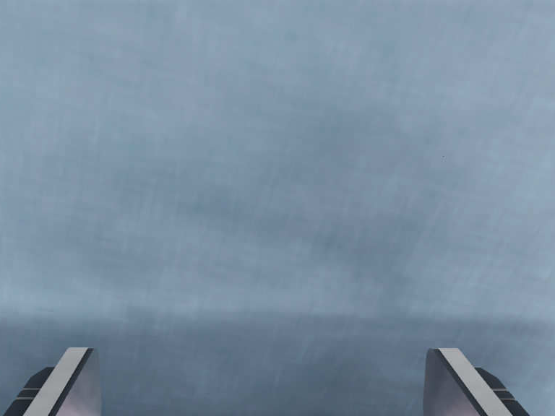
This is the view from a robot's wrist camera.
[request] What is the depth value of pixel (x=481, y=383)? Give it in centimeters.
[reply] around 13.1 centimetres
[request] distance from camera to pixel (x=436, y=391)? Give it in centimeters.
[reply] around 14.5 centimetres
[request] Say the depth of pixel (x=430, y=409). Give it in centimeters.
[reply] around 15.0 centimetres
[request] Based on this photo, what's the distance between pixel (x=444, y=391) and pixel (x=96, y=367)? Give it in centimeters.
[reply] around 8.6 centimetres
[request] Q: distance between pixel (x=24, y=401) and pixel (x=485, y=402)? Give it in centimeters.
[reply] around 10.0 centimetres
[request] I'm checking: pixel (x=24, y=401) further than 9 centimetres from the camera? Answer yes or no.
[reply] yes
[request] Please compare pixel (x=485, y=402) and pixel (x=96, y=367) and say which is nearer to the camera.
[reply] pixel (x=485, y=402)
